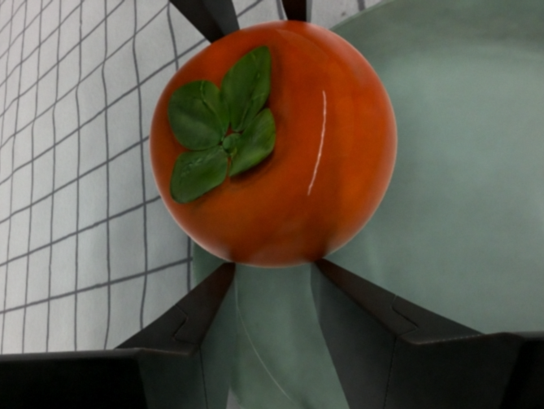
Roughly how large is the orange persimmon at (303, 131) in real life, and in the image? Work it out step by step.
True size ≈ 7.2 cm
Edge pixels: (163, 202), (386, 90)
Size in pixels = √((386 - 163)² + (202 - 90)²) = 250 px
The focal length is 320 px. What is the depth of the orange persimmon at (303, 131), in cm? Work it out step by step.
Distance from the camera = focal length · true size / size in pixels = 320 · 7.2 / 250 = 9.2 cm
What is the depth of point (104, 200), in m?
0.246
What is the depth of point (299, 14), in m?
0.107
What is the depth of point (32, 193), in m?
0.313
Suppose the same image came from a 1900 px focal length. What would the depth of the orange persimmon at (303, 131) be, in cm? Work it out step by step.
Distance from the camera = focal length · true size / size in pixels = 1900 · 7.2 / 250 = 54.7 cm
